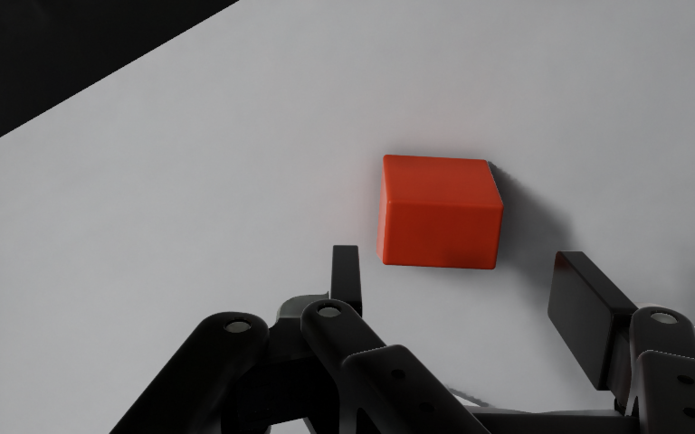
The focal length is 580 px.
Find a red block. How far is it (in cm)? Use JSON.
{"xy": [445, 216], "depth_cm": 19.6}
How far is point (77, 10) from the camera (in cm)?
119.9
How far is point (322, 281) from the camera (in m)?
0.24
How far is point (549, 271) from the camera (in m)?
0.24
